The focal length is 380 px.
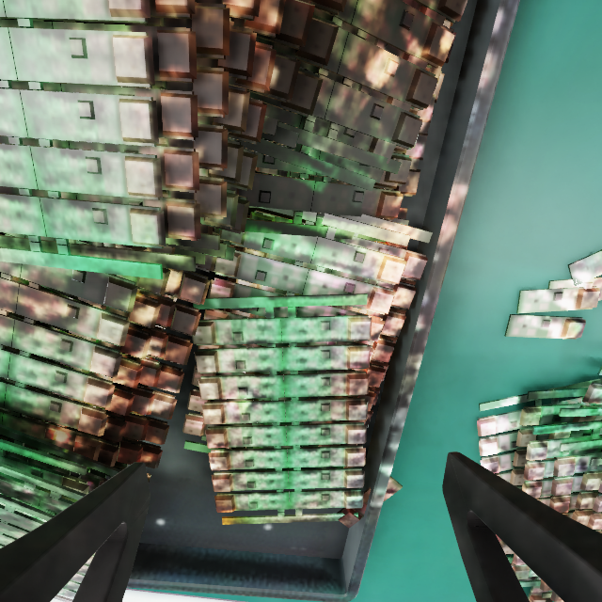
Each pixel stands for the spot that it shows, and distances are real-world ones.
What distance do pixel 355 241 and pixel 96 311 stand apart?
0.087 meters

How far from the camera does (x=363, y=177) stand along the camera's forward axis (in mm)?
125

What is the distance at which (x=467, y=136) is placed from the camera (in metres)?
0.120

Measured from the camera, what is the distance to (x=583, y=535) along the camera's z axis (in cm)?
6.5

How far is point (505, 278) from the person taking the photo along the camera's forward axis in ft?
0.520

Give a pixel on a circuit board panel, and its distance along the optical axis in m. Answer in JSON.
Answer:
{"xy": [237, 359], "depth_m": 0.144}

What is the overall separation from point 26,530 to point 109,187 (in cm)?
11.9

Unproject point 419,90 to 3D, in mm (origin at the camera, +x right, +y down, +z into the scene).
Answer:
(36, -63, 115)

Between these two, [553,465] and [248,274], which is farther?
[553,465]

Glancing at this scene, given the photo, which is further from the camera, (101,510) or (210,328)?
(210,328)

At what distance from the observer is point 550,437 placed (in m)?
0.171

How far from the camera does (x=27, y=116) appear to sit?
3.50 inches

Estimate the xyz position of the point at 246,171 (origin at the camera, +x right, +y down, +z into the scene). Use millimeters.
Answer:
(-14, -33, 99)

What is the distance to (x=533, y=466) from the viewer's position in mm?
173

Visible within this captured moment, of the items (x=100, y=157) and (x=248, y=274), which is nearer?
(x=100, y=157)

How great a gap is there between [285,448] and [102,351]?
8.3cm

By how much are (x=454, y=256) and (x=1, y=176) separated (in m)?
0.150

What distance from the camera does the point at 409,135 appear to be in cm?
12.0
